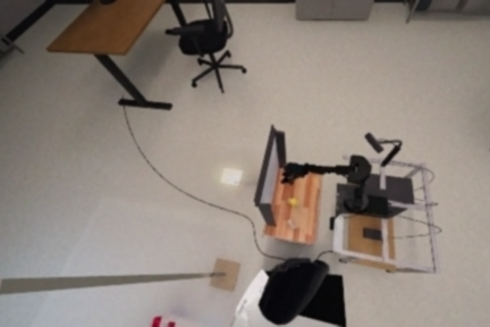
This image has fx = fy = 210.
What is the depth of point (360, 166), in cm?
73.5
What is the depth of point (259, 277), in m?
1.02
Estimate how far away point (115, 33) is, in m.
1.72
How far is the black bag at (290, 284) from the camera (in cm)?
91.4
